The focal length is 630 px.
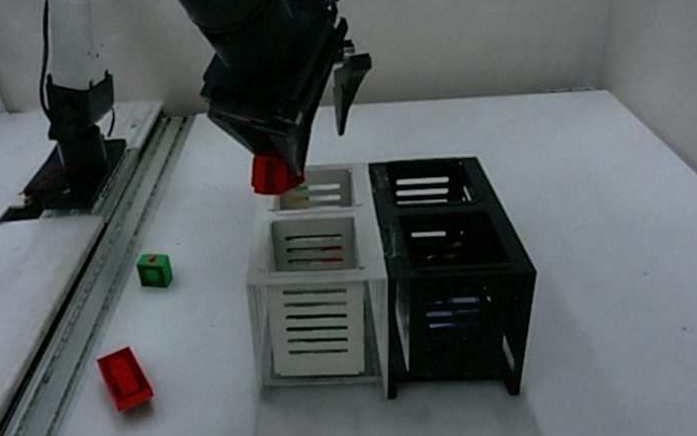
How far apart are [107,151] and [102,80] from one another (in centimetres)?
15.1

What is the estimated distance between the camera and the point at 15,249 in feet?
2.442

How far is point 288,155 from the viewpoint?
1.528 feet

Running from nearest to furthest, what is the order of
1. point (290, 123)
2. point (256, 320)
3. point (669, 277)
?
point (290, 123) → point (256, 320) → point (669, 277)

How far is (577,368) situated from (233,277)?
0.352m

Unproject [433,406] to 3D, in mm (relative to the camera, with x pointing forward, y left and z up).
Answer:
(548, -68, -157)

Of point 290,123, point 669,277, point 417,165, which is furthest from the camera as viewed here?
point 669,277

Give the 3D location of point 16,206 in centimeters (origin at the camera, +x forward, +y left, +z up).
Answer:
(83.7, 46.8, 1.6)

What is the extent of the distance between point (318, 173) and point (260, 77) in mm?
219

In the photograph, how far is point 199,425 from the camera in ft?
1.733

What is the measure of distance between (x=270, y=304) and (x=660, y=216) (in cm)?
50.9

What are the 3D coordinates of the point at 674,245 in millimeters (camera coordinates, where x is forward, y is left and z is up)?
(736, -348, -28)

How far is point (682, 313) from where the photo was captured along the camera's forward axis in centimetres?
64.4

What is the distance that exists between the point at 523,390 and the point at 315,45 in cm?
34.1

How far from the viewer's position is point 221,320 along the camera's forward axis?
2.097ft

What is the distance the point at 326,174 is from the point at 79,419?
0.321 meters

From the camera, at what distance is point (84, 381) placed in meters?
0.591

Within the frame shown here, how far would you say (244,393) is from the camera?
0.558m

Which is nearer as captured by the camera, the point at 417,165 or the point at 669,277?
the point at 417,165

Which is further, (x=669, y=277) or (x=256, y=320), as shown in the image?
(x=669, y=277)

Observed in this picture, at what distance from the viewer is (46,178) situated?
877mm

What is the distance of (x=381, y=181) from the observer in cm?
60.3
